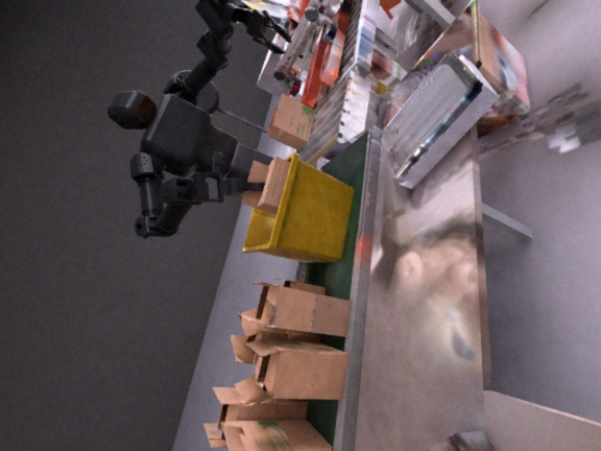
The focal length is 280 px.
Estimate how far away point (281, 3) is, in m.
1.254
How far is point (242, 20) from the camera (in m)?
0.992
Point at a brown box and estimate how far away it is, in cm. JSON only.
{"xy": [293, 127], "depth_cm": 129.8}
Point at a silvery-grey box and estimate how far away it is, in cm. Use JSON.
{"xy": [424, 127], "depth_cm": 81.2}
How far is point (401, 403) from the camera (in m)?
0.690
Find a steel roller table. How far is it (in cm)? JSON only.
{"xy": [360, 96], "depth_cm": 113.1}
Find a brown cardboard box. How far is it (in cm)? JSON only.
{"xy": [269, 196], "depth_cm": 96.2}
